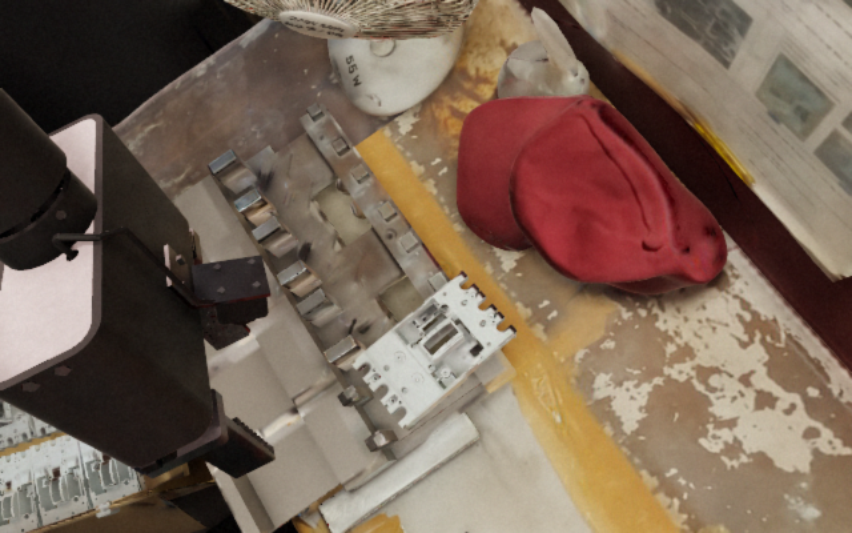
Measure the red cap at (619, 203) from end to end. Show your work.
Actual size ≈ 26.7 cm
Endpoints: (460, 135), (726, 250)
Apparent size = √((726 - 460)² + (250 - 135)²) = 290 px
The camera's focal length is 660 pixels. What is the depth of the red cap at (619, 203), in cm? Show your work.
Distance = focal length · actual size / apparent size = 660 · 26.7 / 290 = 60.8 cm
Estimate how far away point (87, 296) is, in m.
0.227
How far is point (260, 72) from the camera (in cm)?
79.6
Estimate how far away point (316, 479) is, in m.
0.626
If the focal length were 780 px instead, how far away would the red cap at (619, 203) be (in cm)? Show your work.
Distance = focal length · actual size / apparent size = 780 · 26.7 / 290 = 71.8 cm
